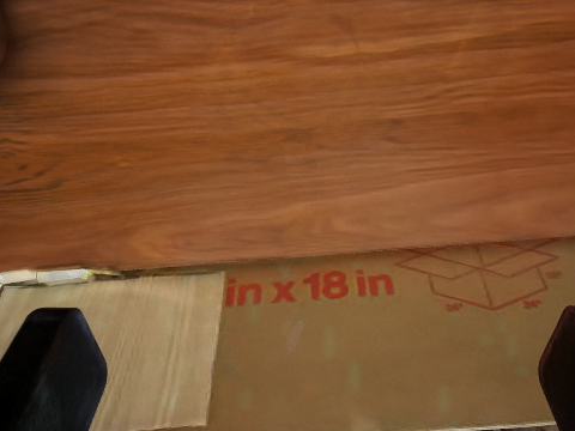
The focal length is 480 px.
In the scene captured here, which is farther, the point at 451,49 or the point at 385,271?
the point at 385,271

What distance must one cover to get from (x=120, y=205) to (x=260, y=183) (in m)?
0.124

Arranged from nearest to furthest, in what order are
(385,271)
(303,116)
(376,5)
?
(376,5) → (303,116) → (385,271)

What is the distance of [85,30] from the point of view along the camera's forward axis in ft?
1.079

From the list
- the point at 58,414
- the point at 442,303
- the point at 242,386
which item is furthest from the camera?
the point at 442,303

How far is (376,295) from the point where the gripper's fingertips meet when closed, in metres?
0.352

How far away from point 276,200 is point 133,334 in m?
0.175

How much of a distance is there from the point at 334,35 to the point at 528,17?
13.0 cm

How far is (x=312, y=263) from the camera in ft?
1.553

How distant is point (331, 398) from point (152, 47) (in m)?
0.288

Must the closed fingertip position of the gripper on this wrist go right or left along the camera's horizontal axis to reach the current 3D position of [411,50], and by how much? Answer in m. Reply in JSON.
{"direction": "right", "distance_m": 0.080}

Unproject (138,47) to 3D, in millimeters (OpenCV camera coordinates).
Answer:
(-100, -114, 335)

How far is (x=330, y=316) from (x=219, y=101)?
207 mm

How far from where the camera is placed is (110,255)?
1.547 feet

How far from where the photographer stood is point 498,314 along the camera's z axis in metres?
0.405

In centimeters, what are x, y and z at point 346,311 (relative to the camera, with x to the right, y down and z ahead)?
(5.3, 8.7, 42.9)

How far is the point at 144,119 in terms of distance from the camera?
1.220 feet

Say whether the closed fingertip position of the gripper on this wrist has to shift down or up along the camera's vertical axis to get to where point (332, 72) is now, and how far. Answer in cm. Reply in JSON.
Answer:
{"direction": "up", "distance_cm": 11.6}

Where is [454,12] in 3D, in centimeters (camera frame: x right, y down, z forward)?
(11.0, -13.4, 31.1)

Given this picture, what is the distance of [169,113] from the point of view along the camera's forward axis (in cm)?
36.8

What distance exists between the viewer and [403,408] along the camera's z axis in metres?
0.358

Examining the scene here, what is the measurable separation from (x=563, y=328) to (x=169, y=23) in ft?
1.014

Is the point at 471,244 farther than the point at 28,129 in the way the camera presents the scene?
Yes

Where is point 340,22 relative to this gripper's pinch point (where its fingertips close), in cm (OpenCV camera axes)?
(2.9, -14.3, 21.9)

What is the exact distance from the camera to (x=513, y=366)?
36.9 centimetres

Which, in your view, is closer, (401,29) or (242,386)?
(401,29)

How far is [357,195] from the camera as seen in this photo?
41.6 cm
